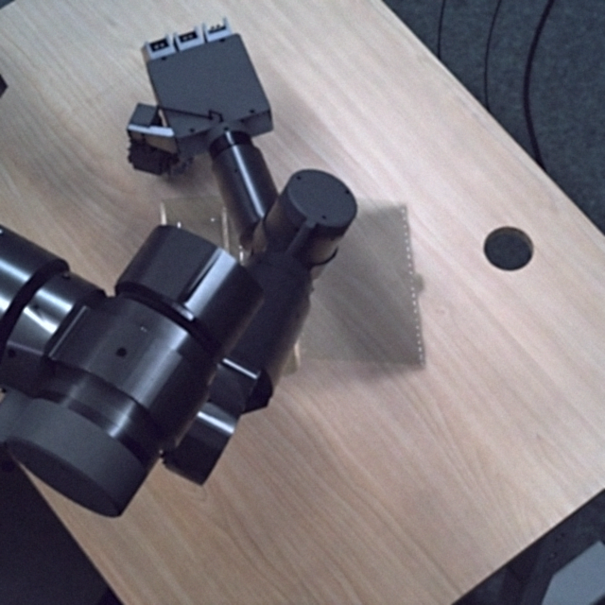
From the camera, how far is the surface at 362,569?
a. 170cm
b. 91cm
a. 170cm
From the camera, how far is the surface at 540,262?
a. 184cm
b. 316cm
a. 184cm
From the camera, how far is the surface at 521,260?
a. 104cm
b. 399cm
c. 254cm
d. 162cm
c. 254cm
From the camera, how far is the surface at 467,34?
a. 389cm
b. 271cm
b. 271cm
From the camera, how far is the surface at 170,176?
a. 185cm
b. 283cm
a. 185cm
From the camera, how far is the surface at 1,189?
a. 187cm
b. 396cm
a. 187cm
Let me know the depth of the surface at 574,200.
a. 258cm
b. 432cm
a. 258cm
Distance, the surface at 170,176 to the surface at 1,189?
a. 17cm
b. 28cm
a. 17cm
